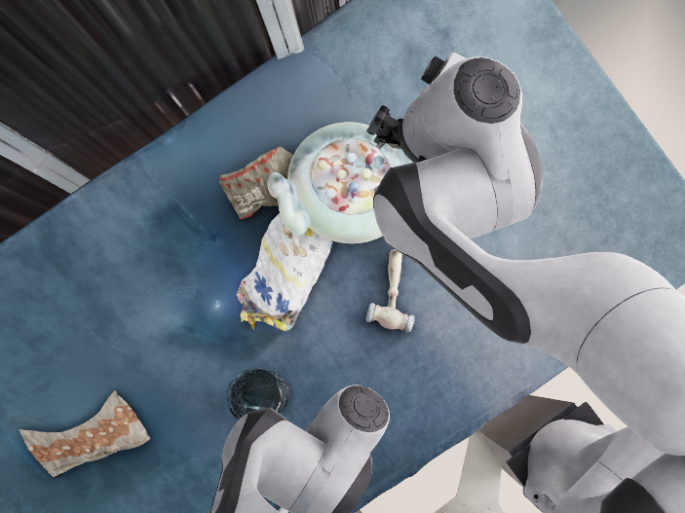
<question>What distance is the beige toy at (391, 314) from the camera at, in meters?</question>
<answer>Depth: 1.27 metres.</answer>
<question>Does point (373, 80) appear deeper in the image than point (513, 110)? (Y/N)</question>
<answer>Y</answer>
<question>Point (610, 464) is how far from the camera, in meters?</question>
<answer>Depth: 0.89 metres.</answer>
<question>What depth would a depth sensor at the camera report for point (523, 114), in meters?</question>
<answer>About 1.34 metres.</answer>
